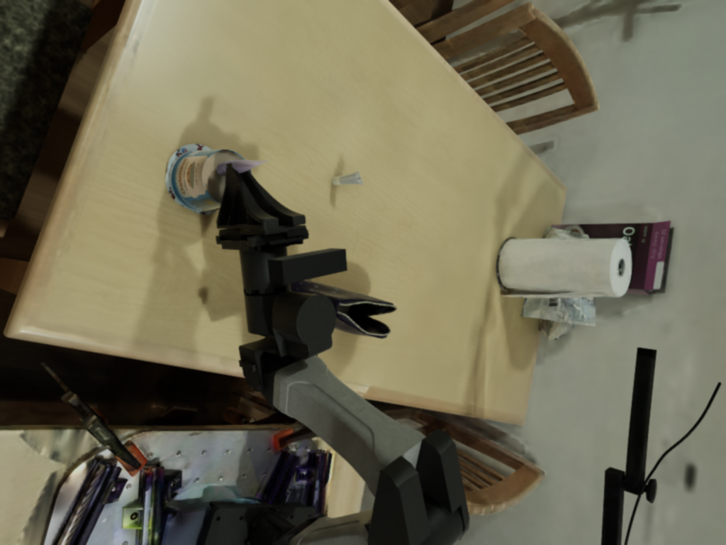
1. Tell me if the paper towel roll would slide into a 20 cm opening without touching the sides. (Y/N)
Y
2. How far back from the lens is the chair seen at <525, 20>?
The camera is 118.1 cm from the chair seen at <525, 20>.
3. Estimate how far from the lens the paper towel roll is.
Close to 116.5 cm.
